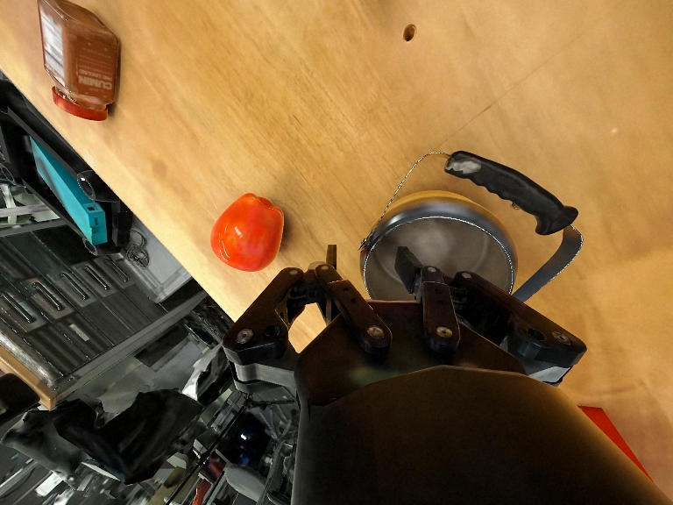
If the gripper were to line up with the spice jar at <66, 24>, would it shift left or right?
left

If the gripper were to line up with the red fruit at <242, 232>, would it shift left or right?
left

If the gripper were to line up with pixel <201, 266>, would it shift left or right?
left

